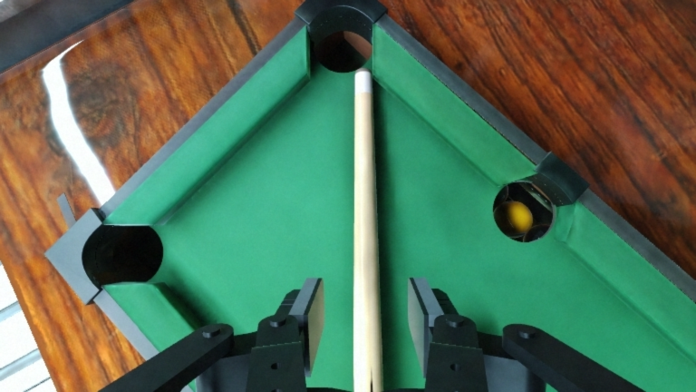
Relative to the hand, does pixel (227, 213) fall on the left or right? Easy: left.
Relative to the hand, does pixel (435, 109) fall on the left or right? Easy: right.
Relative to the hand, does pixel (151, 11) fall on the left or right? Easy: left.
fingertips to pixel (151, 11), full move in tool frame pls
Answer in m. Move the gripper 0.177 m to the left, 0.177 m up and 0.160 m forward.
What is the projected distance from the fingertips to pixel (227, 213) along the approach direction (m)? 0.063 m along the approach axis.
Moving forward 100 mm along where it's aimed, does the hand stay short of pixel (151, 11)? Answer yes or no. yes
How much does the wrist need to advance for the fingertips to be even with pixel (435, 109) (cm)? 6.4 cm in the pointing direction.
